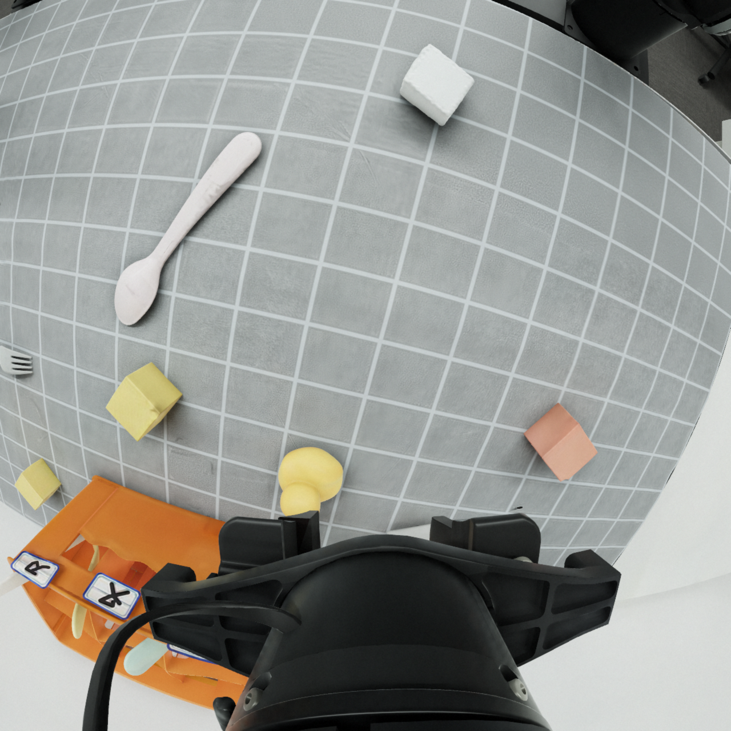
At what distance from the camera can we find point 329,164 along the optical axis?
0.19 metres

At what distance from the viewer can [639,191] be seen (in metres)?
0.19

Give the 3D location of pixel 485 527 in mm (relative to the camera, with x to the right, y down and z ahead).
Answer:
(36, 49, 97)

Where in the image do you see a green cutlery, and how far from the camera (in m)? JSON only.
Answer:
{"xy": [145, 652], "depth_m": 0.143}

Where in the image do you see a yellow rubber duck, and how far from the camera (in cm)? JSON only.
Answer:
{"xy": [305, 478], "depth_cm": 23.1}

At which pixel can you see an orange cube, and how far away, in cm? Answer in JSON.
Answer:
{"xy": [561, 442], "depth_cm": 21.3}

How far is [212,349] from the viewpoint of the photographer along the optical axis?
0.23 metres

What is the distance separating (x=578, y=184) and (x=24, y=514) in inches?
26.10

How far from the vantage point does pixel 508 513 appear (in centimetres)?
27.2

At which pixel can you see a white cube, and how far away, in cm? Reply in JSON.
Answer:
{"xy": [433, 84], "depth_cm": 15.5}

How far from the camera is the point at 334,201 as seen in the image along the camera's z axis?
20.2cm

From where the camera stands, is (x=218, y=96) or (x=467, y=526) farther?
(x=218, y=96)

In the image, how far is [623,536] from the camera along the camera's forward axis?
0.959ft

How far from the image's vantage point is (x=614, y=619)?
1.223 ft

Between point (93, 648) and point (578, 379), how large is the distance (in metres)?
0.48

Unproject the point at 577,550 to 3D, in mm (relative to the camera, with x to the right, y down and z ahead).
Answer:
(219, 192, 294)

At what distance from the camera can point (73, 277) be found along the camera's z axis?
209 millimetres

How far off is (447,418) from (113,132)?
32.3 centimetres

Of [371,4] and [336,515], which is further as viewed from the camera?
[336,515]

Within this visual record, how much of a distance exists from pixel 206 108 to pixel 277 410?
8.42 inches

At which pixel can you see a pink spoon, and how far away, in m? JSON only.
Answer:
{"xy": [129, 288], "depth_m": 0.201}

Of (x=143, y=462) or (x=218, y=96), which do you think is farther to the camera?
(x=143, y=462)
